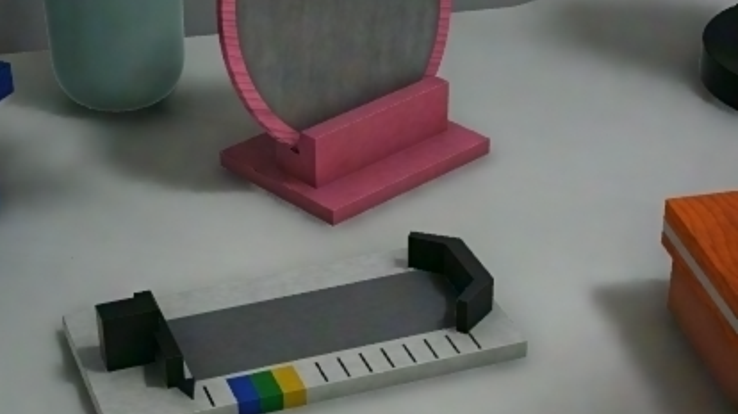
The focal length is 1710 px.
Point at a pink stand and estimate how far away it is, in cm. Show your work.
Location: (344, 173)
Edges: (343, 114), (374, 206)
Span in pixels = sqrt((374 - 343)**2 + (206 - 114)**2) = 97 px
Actual span ~ 4.4 cm
Depth = focal length * actual span / span in pixels = 1710 * 4.4 / 97 = 77.6 cm
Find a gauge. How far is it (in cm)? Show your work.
Location: (316, 323)
Edges: (84, 378), (493, 289)
Span in pixels = sqrt((493 - 84)**2 + (378 - 289)**2) = 419 px
Actual span ~ 16.3 cm
Depth = focal length * actual span / span in pixels = 1710 * 16.3 / 419 = 66.5 cm
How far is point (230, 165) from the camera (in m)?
0.803
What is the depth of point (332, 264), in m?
0.718
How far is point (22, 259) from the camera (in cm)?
74.8
